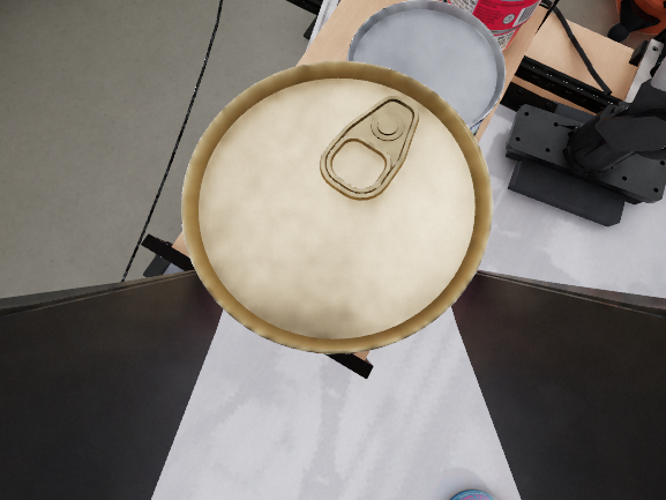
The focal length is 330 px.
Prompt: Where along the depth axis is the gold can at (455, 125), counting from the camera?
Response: 93 mm

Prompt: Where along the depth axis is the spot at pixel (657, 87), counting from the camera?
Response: 287 mm

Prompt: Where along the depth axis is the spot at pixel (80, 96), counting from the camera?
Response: 1441 mm

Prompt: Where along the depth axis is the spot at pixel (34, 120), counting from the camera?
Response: 1421 mm

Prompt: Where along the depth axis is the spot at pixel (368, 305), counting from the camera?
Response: 85 mm

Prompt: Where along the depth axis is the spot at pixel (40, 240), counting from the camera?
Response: 1313 mm

